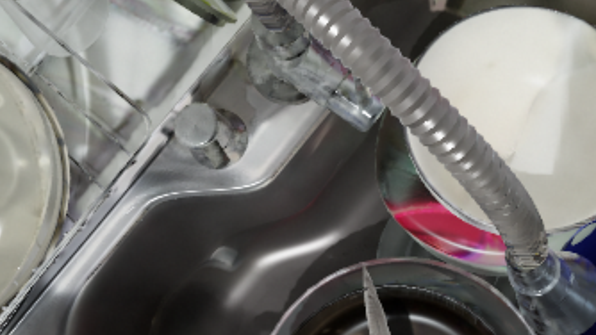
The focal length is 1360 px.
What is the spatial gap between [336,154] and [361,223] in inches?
3.59

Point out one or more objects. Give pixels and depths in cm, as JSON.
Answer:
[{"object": "short grey cylinder", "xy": [206, 138], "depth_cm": 75.5}]

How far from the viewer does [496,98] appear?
0.881 m

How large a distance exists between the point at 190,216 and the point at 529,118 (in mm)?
229

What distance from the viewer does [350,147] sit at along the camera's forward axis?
940mm

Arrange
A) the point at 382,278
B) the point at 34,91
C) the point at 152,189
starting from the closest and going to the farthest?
1. the point at 34,91
2. the point at 152,189
3. the point at 382,278

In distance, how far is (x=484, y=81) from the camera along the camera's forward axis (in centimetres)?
87.8

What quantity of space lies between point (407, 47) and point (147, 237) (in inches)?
10.08

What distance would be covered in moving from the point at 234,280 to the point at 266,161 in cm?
19.9

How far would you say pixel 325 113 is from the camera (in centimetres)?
81.5

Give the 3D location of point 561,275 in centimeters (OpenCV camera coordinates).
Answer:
(12.4, 5.1, 63.8)

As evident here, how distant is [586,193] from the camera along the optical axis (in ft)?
2.776

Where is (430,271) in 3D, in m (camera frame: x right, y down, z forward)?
(0.091, 0.072, 0.928)

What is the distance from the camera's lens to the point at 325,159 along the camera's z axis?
0.890 meters

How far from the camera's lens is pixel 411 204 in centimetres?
88.9

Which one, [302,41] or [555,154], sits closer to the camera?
[302,41]

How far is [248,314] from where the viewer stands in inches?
39.00

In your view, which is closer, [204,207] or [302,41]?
[302,41]
